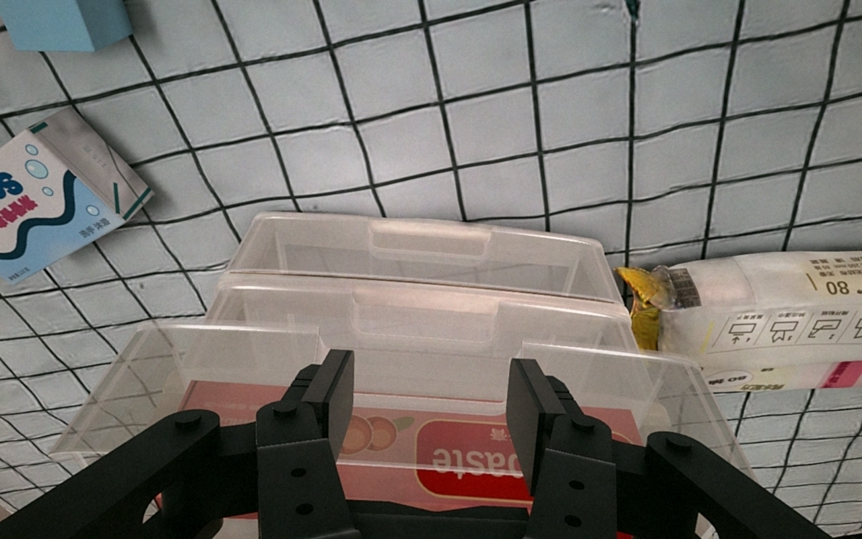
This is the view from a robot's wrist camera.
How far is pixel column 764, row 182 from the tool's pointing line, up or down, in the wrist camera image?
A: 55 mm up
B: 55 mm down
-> A
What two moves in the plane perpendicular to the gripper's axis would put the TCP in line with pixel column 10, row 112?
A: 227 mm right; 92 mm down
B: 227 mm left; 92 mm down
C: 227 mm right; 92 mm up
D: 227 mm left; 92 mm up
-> D
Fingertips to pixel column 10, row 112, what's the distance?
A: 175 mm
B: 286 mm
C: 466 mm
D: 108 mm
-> B
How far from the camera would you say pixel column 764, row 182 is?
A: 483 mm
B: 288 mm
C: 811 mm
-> B
